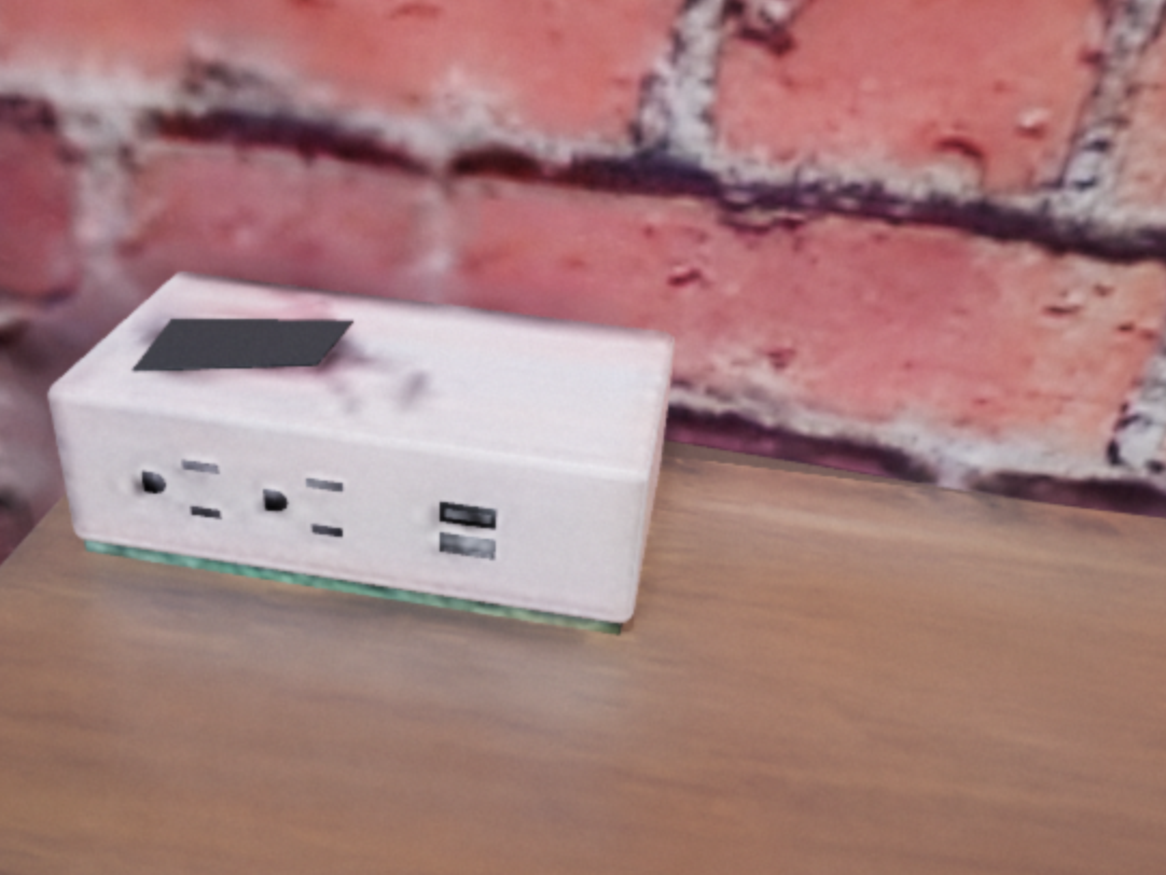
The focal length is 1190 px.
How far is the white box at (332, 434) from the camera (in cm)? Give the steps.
Physical size ≈ 14.0 cm
Opposite edges: (50, 390), (656, 485)
Size in the image = sqrt((656 - 50)^2 + (485 - 390)^2) = 613 px
Distance from the camera = focal length * physical size / size in the image = 1190 * 14.0 / 613 = 27.2 cm
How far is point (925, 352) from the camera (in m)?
0.322
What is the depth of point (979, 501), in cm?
33.6
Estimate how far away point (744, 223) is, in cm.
31.5
